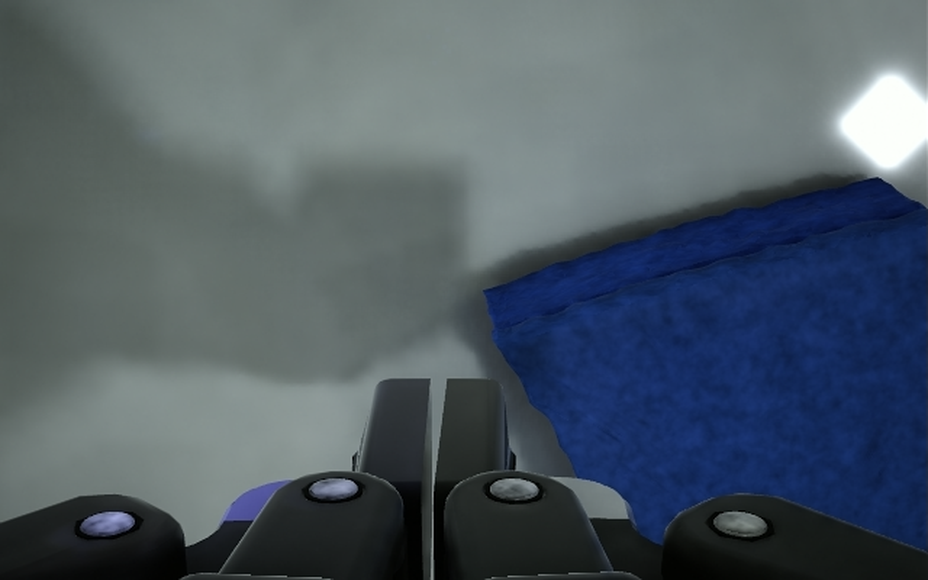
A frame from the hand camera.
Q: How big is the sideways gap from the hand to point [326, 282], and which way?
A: Estimate: 2.0 centimetres left.
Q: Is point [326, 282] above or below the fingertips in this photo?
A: Point [326, 282] appears above the fingertips in the photo.
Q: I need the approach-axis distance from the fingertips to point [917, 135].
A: 4.4 centimetres or so.
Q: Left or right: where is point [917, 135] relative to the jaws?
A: Easy: right.
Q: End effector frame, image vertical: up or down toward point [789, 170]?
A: Up, as the camera sees it.
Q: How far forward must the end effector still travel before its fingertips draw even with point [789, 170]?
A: Looks like 4.4 centimetres.
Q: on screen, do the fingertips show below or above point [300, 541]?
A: In the picture, the fingertips are above point [300, 541].
